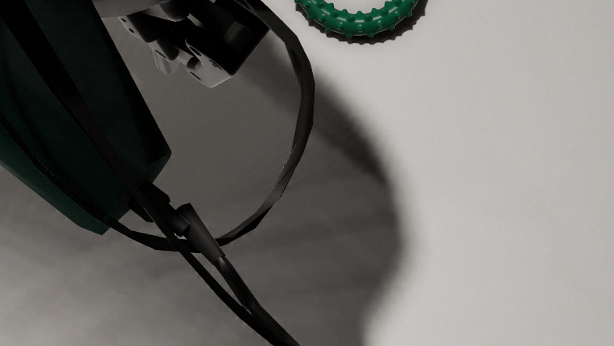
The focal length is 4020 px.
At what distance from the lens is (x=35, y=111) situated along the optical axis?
57.38 inches

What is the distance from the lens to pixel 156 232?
1.726 metres

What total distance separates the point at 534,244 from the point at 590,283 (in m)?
0.029

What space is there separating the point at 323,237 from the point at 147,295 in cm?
8.1

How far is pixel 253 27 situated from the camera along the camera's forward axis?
61.37 inches

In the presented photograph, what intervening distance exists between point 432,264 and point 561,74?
0.358 ft

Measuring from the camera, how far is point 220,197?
173.5cm

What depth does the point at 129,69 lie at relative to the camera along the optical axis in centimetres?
175.6

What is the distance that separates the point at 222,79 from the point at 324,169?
0.177m

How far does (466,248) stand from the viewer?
68.34 inches

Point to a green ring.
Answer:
(354, 27)

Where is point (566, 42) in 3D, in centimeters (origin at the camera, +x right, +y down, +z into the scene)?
(11.5, -5.8, 177.9)

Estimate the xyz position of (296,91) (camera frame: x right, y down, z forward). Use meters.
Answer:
(-0.005, -0.036, 1.759)

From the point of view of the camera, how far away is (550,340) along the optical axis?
5.650 ft

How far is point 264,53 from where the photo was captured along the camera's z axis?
1.765 m
